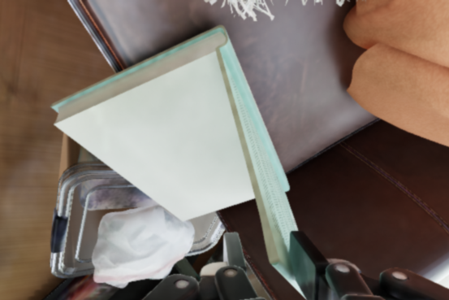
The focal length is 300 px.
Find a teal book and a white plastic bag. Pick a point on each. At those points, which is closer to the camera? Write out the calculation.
Teal book: at (187, 98), depth ≈ 24.4 cm
White plastic bag: at (135, 257), depth ≈ 61.5 cm
Compare the depths: 24.4 < 61.5
Answer: teal book
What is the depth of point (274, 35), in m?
0.253
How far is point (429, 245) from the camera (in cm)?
38.2
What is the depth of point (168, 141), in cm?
28.3
